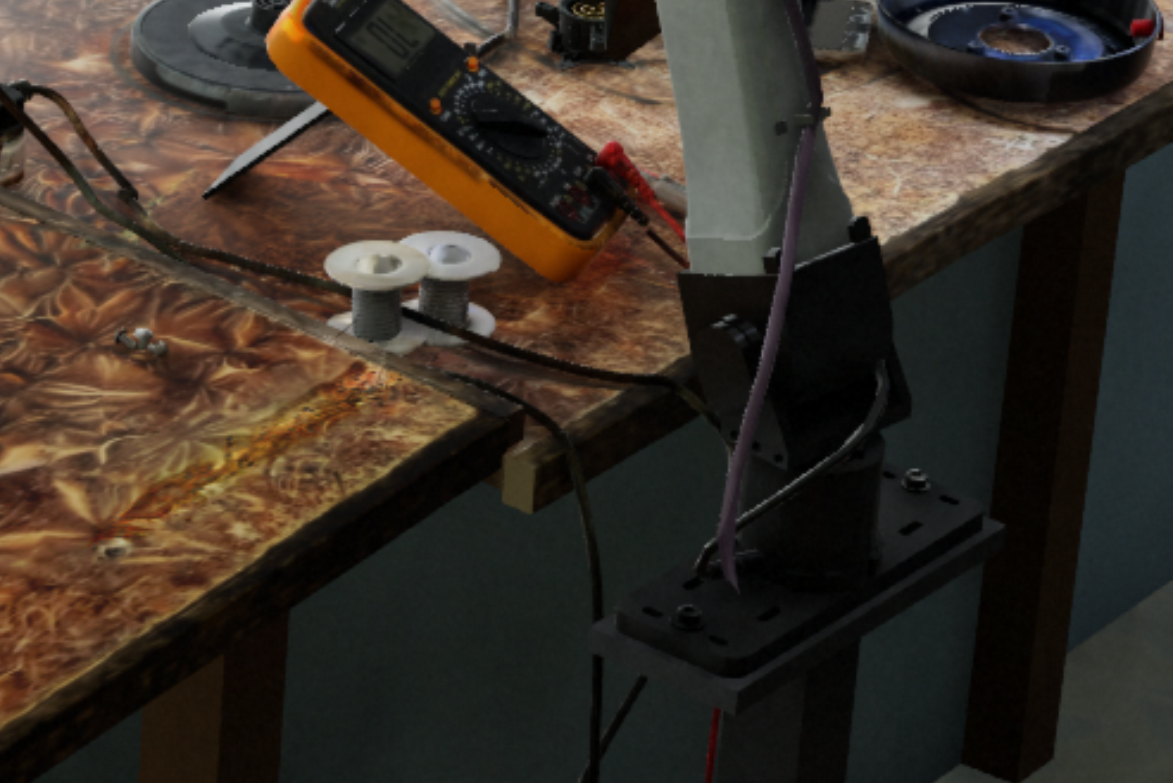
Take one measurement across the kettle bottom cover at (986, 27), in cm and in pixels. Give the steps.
True size ~ 15.4 cm
Opposite edges: (877, 27), (1162, 27)
Size in pixels = 1162 - 877 = 285 px
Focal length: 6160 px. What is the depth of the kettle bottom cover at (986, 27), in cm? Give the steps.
Distance from the camera = focal length * true size / size in pixels = 6160 * 15.4 / 285 = 332.9 cm
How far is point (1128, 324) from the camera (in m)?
4.698
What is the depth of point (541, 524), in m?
4.035
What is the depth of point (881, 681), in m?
4.488
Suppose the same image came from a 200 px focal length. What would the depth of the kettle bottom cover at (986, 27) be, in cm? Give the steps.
Distance from the camera = focal length * true size / size in pixels = 200 * 15.4 / 285 = 10.8 cm
